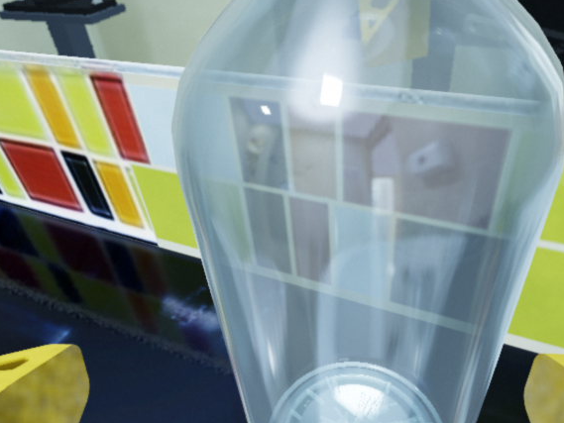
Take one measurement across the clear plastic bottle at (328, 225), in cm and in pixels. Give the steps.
True size: about 5.1 cm
Opposite edges: (192, 225), (543, 225)
Apparent size = 543 - 192 = 351 px
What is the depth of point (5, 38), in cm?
19.3
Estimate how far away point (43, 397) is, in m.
0.082
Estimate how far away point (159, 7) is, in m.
0.152
